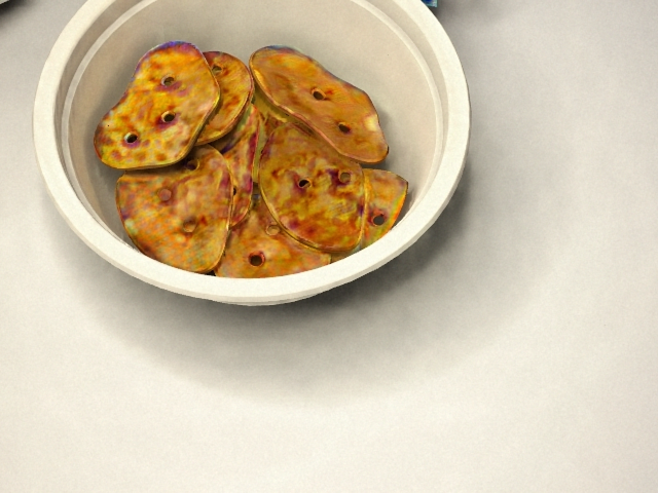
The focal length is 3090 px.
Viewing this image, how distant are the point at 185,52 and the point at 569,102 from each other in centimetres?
14.8

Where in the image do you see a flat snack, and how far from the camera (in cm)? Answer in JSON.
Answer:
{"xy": [338, 211], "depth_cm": 110.2}

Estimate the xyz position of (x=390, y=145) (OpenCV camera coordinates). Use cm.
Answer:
(2.3, -3.7, 114.0)

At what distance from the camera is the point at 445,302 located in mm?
1119

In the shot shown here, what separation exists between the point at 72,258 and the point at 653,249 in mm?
213

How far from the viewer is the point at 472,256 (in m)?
1.129

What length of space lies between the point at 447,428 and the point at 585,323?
6.6cm

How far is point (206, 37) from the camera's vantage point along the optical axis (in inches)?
45.13

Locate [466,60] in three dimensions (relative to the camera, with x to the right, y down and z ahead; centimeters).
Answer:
(5.2, -7.1, 117.4)

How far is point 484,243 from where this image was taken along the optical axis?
1.132 m

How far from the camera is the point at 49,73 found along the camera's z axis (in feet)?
3.604

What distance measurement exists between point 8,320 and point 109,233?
7.2cm

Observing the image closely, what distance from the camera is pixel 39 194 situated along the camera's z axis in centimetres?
114.3

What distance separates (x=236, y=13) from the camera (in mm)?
1142

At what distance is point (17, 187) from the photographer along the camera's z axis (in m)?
1.145
